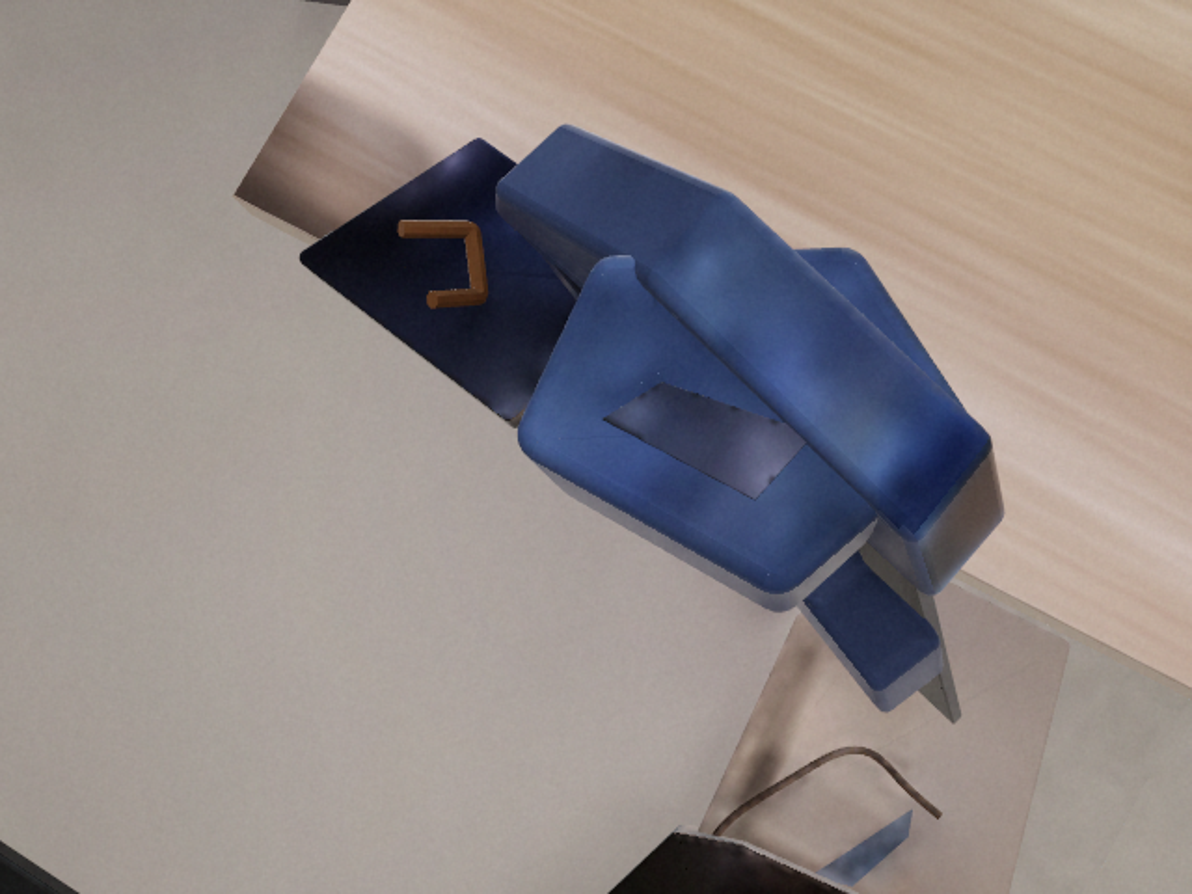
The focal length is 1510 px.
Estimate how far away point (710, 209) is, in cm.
20.1
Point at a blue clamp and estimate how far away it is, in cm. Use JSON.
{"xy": [706, 311], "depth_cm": 19.9}
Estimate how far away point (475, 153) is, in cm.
27.5
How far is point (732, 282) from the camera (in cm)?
19.9
